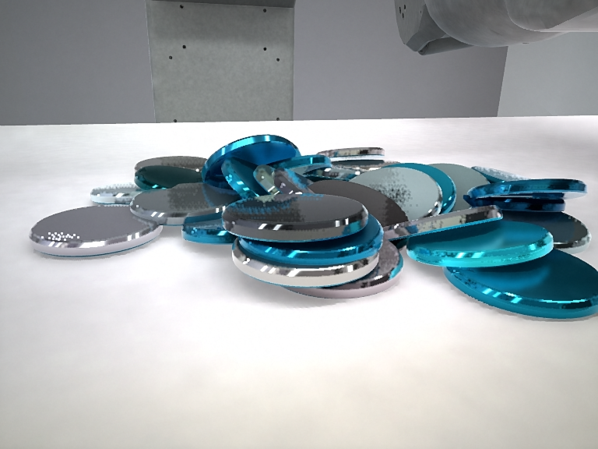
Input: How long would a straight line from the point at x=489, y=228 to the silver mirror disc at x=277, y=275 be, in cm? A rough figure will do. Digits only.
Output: 5
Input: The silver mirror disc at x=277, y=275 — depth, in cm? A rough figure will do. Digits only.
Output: 7
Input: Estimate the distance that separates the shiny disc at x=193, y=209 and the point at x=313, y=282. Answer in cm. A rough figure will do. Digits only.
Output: 4
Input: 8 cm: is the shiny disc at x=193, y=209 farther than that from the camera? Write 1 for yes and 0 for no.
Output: 1
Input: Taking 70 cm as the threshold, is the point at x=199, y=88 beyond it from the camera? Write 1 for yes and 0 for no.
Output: 0
